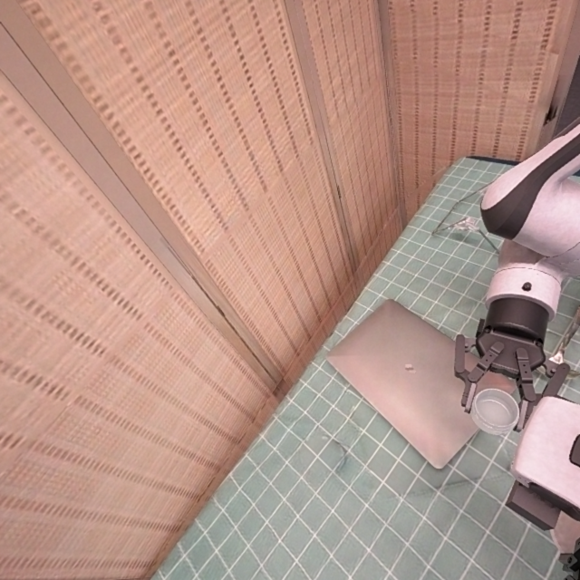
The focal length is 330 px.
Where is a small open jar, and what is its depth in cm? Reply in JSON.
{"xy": [495, 414], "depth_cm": 43.8}
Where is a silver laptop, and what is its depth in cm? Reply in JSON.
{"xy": [377, 359], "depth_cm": 70.7}
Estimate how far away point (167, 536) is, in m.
0.664
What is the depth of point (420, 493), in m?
0.558
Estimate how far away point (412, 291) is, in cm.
79.8
